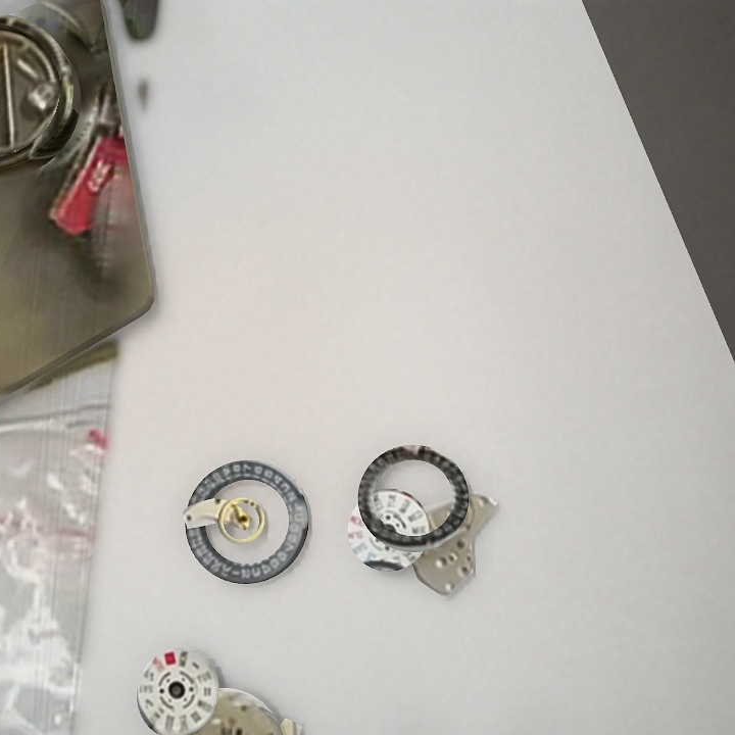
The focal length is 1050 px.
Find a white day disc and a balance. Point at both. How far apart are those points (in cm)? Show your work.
White day disc: pixel (181, 675), depth ≈ 21.5 cm
Balance: pixel (215, 516), depth ≈ 21.8 cm
Offset in the image plane ≈ 3.3 cm
Depth offset = 21.8 - 21.5 = 0.3 cm
Distance = √(offset in the image plane² + depth offset²) = √(3.3² + 0.3²) = 3.3 cm
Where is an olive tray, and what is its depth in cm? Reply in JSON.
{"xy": [11, 159], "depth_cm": 22.0}
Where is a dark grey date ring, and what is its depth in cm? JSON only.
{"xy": [294, 544], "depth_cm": 22.0}
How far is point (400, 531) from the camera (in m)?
0.220
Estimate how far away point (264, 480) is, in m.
0.222
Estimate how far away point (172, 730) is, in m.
0.212
